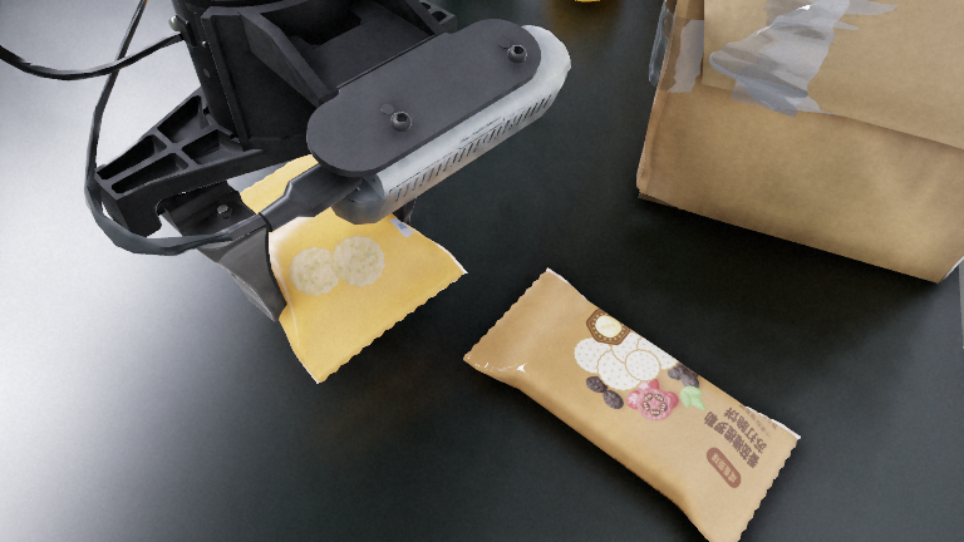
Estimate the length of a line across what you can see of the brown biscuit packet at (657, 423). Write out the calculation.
Real span: about 13.8 cm
Opposite edges: (500, 318), (765, 496)
Span in the image = sqrt((765 - 500)^2 + (496 - 318)^2) = 319 px
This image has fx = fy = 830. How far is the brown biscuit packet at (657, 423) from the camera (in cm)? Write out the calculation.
Depth = focal length * real span / span in the image = 830 * 13.8 / 319 = 35.9 cm
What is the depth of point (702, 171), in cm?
41.7
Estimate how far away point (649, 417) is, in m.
0.356
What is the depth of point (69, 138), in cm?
44.6
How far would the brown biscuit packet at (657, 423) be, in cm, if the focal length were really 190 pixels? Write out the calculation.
Depth = focal length * real span / span in the image = 190 * 13.8 / 319 = 8.2 cm
